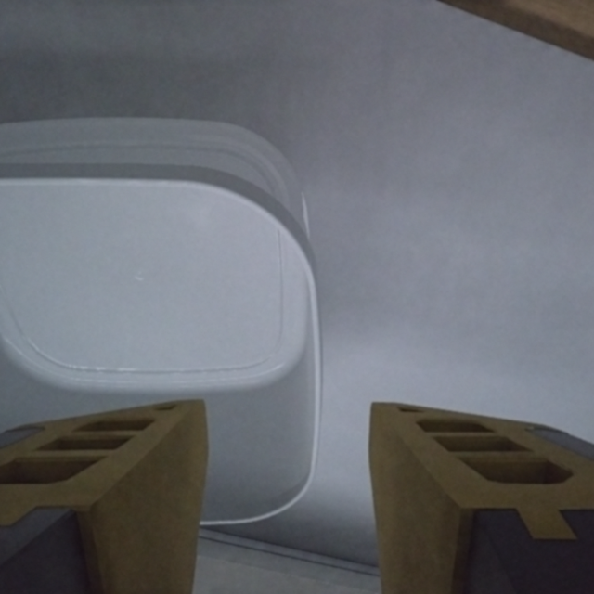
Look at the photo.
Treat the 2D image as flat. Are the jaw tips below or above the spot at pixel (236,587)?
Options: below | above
above

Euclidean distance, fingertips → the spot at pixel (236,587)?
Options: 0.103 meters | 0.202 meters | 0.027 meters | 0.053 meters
0.202 meters

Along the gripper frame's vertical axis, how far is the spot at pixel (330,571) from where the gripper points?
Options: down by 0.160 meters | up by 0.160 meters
down by 0.160 meters

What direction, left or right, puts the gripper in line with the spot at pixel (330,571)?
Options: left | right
right

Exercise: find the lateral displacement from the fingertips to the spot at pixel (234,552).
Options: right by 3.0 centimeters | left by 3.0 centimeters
left by 3.0 centimeters

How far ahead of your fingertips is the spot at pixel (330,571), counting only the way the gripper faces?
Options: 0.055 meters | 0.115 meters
0.115 meters

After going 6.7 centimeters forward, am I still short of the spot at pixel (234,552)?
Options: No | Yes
Yes

